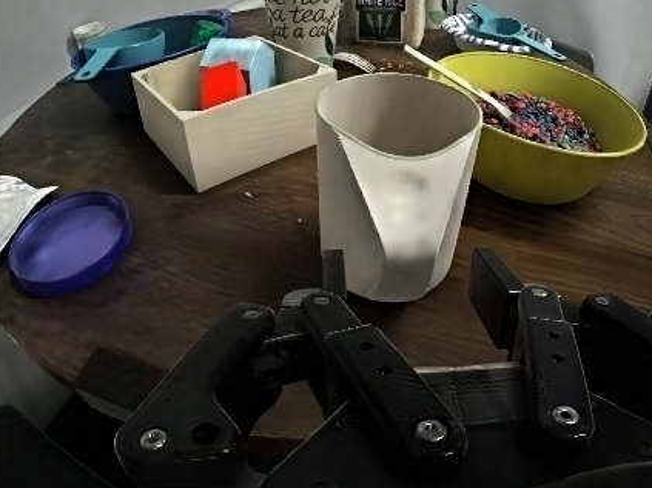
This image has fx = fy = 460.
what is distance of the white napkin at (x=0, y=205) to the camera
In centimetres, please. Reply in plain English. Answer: The white napkin at (x=0, y=205) sits about 32.4 cm away.
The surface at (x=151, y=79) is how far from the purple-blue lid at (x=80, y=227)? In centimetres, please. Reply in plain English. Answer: About 15.7 cm.
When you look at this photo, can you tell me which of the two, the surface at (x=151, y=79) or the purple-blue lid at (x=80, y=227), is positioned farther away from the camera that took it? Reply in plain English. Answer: The surface at (x=151, y=79) sits farther back.
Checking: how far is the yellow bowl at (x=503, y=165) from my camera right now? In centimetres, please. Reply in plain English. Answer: About 28.8 cm from the camera.
